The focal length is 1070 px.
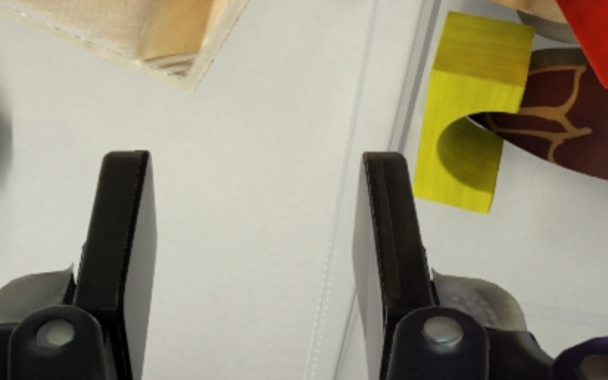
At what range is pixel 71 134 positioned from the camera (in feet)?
1.373

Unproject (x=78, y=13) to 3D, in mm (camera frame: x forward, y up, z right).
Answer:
(286, 48, -61)

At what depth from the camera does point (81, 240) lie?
1.570 feet

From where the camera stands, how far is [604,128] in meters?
0.356

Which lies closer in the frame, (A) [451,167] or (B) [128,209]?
(B) [128,209]

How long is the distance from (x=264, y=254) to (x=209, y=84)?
0.351 ft

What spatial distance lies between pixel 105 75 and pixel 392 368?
0.278 metres

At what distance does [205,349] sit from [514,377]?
0.418 meters

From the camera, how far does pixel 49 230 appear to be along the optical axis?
47.5 centimetres

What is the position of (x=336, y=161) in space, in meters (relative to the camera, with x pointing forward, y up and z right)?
(0.410, 0.011, 0.012)

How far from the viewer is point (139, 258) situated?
15.8cm

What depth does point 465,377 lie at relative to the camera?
0.129 m

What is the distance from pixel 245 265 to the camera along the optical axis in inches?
18.76

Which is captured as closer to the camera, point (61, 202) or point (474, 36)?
point (474, 36)

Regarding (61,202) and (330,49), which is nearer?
(330,49)

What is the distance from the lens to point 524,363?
5.46 inches

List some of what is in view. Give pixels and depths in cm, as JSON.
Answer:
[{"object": "yellow block", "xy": [482, 74], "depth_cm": 31.8}]
